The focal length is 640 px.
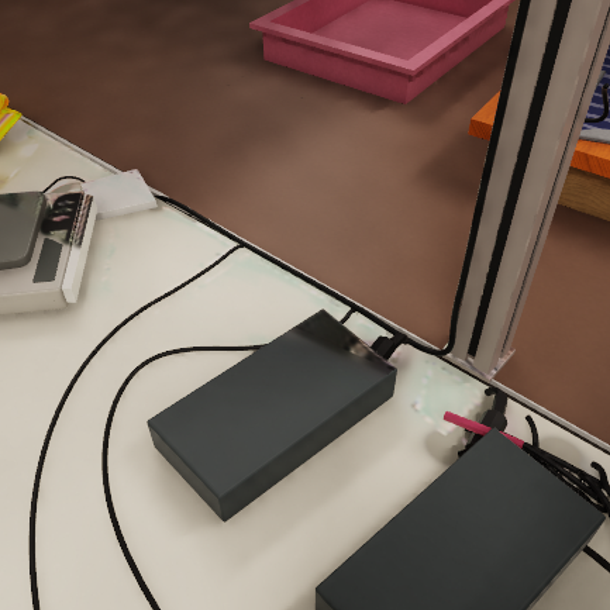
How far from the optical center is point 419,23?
1.136 m

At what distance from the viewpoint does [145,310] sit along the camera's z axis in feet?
2.115

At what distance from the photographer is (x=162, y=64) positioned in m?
1.044

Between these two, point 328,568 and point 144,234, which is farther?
point 144,234

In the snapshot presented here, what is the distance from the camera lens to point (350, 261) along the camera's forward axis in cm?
69.2

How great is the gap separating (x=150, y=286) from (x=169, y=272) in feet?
0.092

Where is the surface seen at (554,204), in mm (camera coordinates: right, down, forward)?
(181, -73, 472)

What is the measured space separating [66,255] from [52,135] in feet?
1.034

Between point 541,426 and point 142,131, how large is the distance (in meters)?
0.648

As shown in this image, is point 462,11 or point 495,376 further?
point 462,11

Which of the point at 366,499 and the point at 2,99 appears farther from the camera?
the point at 2,99

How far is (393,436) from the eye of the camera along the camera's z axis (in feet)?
1.760

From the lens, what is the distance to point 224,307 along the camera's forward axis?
646 mm

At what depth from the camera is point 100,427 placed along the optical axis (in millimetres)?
545

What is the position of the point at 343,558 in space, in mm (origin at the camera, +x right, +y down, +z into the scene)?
(27, 183, 462)

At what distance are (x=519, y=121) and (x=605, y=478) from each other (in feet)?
0.907

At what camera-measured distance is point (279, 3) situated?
4.015 ft

